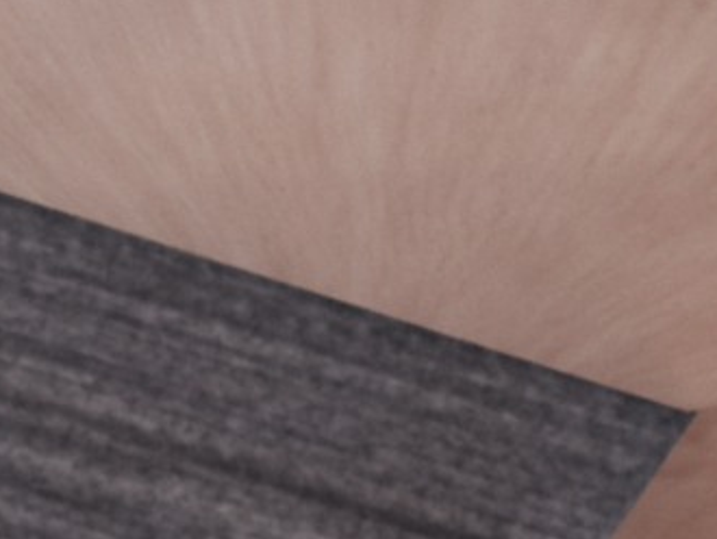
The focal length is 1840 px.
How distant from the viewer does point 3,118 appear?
647 mm

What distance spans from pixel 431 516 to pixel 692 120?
0.641m

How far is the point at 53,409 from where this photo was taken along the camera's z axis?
967mm

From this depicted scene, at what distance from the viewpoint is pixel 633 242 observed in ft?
1.604

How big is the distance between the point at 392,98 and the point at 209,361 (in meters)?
0.576

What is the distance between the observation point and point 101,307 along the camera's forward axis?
0.973 m

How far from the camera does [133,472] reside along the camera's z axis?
0.964 m

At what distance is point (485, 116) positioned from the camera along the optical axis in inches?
15.53

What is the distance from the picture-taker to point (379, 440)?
96.6 centimetres

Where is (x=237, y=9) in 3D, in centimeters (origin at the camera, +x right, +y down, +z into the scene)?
(-2.4, -5.2, 37.0)

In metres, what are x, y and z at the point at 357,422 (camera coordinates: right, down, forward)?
(-0.001, 0.081, 0.967)

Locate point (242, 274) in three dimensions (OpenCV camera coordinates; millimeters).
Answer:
(-62, 3, 976)

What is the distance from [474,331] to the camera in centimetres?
85.9

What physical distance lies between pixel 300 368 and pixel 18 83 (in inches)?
17.05

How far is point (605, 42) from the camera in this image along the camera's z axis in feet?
1.013

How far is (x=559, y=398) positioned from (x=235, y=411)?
171 millimetres
